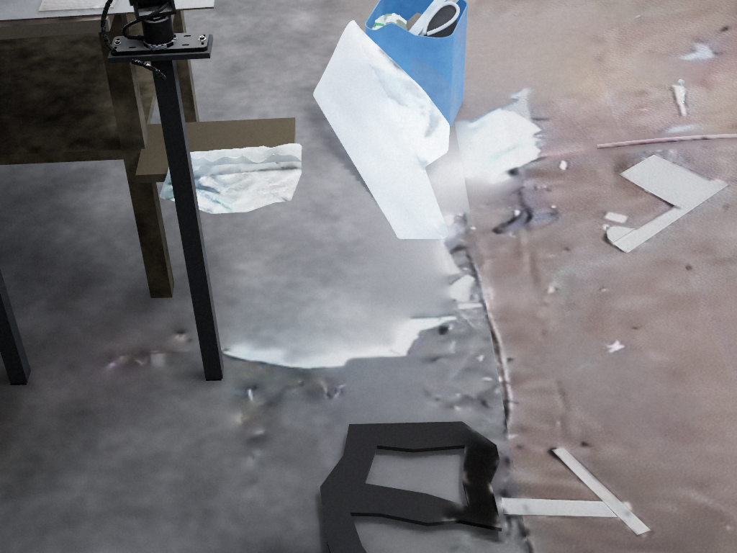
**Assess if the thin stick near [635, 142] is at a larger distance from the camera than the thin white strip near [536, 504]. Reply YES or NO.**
YES

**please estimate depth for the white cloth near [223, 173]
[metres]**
2.80 meters

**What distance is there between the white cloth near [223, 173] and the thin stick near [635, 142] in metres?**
1.62 meters

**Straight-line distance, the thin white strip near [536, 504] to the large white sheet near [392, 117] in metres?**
1.50 meters

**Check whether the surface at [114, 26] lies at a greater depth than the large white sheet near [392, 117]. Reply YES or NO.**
NO

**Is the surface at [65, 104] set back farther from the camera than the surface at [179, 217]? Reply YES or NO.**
YES

